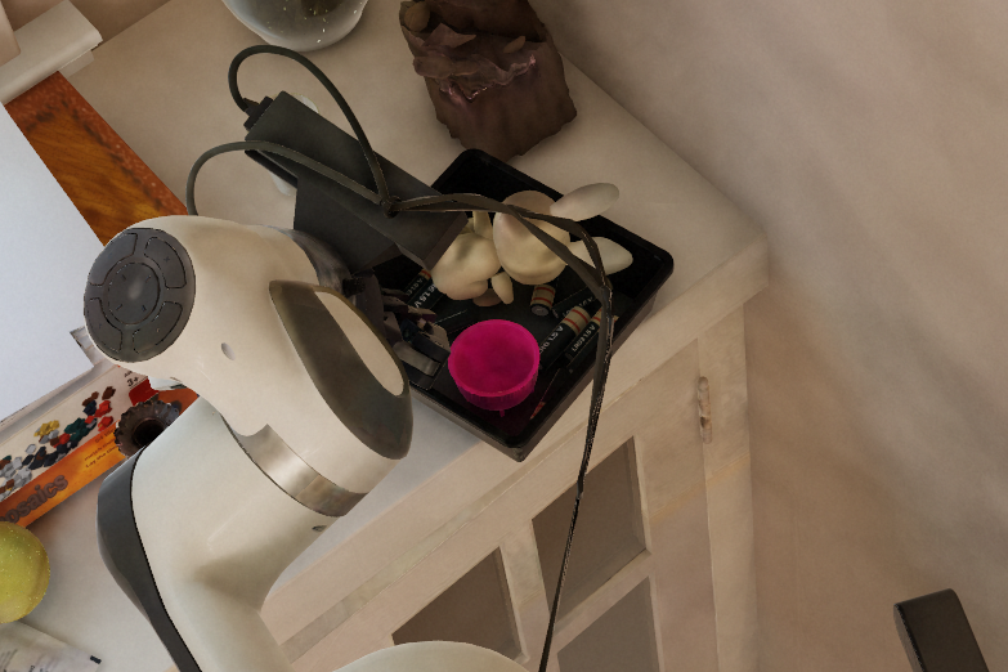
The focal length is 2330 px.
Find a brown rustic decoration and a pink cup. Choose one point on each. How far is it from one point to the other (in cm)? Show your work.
Brown rustic decoration: at (483, 90), depth ≈ 156.3 cm
Pink cup: at (502, 362), depth ≈ 151.5 cm
Offset in the image plane ≈ 18.1 cm
Depth offset = 156.3 - 151.5 = 4.8 cm
Distance = √(offset in the image plane² + depth offset²) = √(18.1² + 4.8²) = 18.7 cm
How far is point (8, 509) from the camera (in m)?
1.482
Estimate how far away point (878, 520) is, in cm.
168.1
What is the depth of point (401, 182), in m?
1.298
